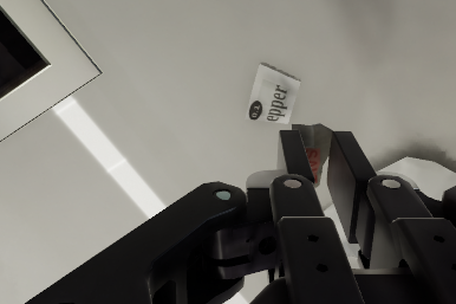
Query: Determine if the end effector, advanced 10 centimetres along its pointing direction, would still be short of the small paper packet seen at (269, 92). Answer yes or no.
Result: No.
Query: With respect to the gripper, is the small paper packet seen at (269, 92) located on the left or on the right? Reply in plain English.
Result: Horizontally, the small paper packet seen at (269, 92) is offset from the gripper to the left.
